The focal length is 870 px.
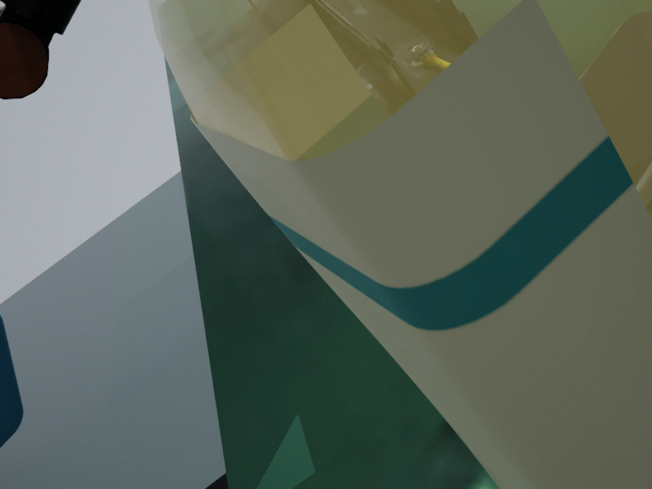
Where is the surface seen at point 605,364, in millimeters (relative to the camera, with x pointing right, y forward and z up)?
(39, 120, -17)

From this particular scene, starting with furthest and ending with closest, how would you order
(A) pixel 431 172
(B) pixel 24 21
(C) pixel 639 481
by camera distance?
(B) pixel 24 21
(C) pixel 639 481
(A) pixel 431 172

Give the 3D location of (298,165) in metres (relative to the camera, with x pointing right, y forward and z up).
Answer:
(-0.003, 0.106, 0.010)

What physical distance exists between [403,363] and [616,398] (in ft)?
0.151

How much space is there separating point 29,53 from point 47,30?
0.032 metres

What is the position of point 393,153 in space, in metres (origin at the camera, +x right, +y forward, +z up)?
(0.008, 0.101, 0.011)

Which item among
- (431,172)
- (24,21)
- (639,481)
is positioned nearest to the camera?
(431,172)

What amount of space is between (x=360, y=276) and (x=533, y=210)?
0.028 m

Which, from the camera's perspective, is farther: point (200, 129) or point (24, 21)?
point (24, 21)

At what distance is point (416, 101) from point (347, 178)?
0.012 meters

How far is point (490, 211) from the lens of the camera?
4.21 inches

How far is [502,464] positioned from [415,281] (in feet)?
0.165

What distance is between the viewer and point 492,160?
10.5cm

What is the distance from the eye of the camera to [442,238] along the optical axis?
0.348ft

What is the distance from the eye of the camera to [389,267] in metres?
0.111

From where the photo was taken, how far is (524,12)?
0.102 m

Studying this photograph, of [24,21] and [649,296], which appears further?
[24,21]

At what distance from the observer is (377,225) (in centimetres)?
10.6

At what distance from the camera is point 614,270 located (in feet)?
0.384

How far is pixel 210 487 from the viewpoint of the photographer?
1060 millimetres

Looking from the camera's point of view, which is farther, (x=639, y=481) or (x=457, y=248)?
(x=639, y=481)

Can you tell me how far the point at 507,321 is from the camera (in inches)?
4.43

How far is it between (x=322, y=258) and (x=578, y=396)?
0.151ft
